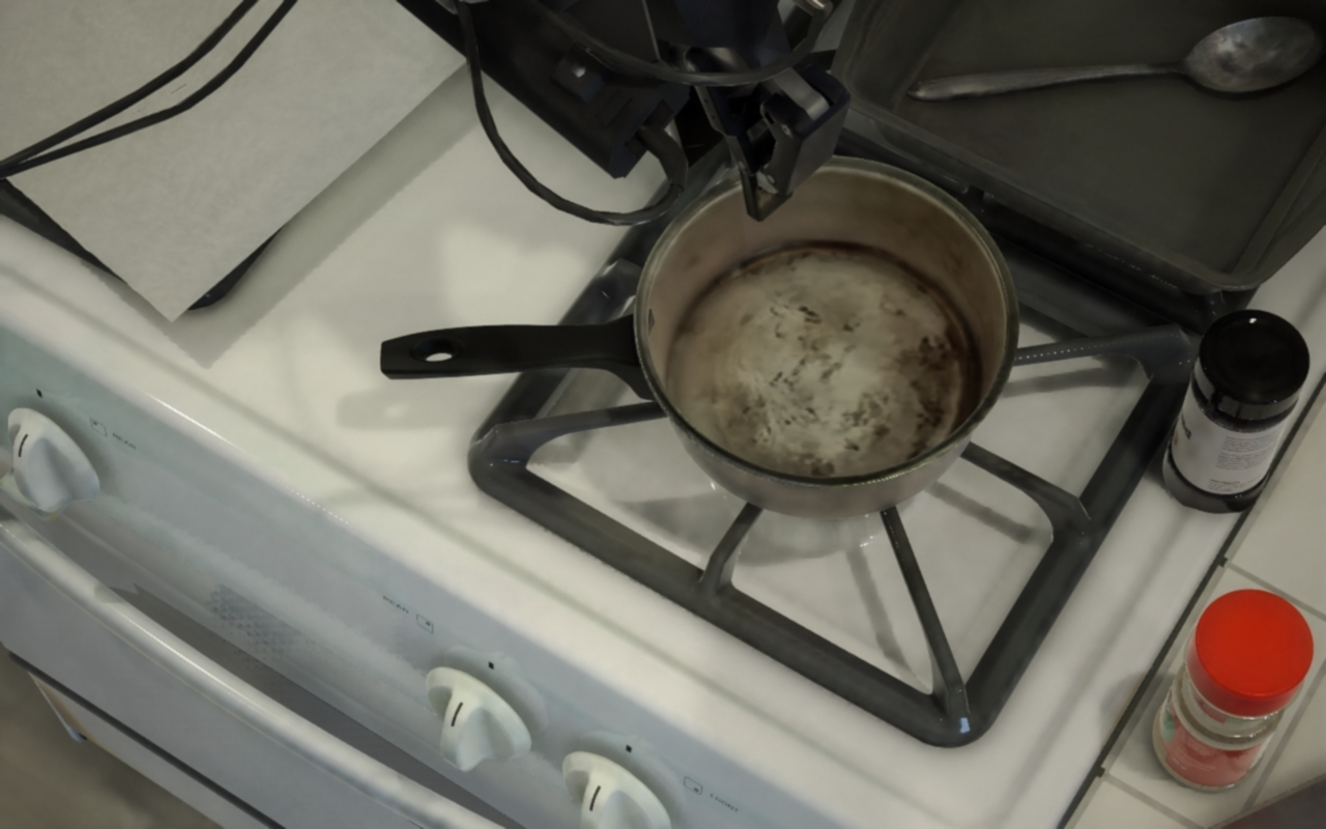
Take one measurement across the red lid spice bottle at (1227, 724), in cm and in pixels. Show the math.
Real size ≈ 4.3 cm
Opposite edges: (1167, 694), (1267, 744)
Size in the image = √((1267 - 1167)² + (744 - 694)²) = 112 px
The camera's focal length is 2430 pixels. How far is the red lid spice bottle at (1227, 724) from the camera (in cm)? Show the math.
Distance from the camera = focal length · real size / size in the image = 2430 · 4.3 / 112 = 93.3 cm
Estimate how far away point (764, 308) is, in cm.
109.3
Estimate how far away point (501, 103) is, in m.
1.188
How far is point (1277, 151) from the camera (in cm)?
112.0
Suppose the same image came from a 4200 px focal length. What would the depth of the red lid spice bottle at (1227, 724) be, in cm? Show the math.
Distance from the camera = focal length · real size / size in the image = 4200 · 4.3 / 112 = 161.2 cm
